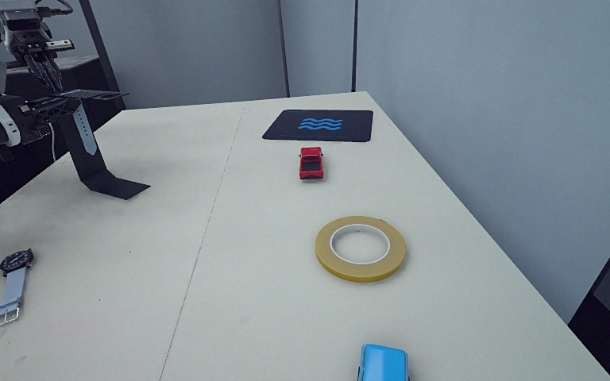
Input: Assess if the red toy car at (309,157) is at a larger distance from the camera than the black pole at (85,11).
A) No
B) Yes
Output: A
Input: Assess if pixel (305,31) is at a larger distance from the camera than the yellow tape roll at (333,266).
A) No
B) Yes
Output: B
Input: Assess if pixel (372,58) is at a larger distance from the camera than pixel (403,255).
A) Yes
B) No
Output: A
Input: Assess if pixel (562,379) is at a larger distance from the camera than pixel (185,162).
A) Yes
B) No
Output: B
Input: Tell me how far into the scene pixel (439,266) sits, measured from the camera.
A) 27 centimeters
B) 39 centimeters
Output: B
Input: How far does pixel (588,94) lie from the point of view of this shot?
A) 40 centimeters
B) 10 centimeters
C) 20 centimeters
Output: A
